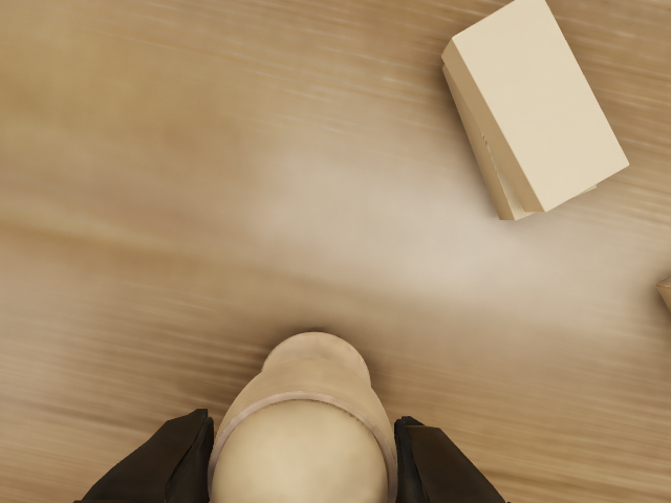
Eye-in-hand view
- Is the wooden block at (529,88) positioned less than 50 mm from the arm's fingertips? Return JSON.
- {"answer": false}
